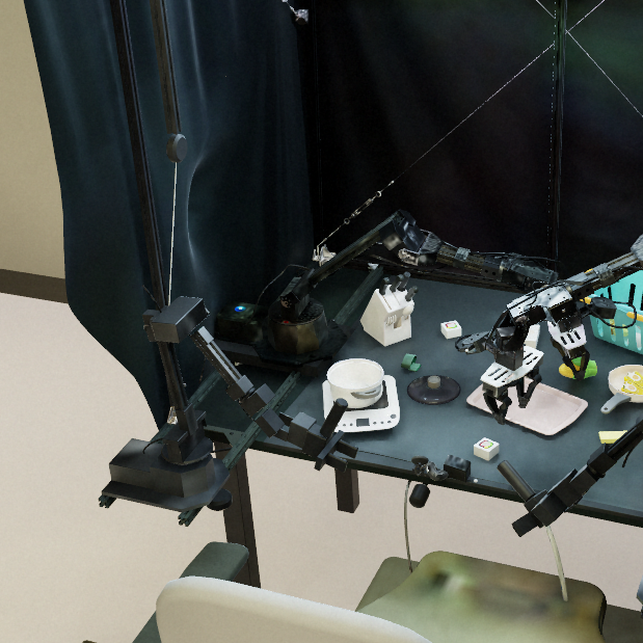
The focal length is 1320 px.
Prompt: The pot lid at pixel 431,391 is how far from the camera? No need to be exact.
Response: 2.8 meters.

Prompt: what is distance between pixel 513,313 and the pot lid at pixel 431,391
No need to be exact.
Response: 0.4 meters.

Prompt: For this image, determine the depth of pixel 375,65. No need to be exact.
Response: 3.0 meters.

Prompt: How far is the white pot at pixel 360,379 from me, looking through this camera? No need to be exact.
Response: 2.8 meters.

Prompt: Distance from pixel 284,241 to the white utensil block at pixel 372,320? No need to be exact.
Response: 0.3 meters.

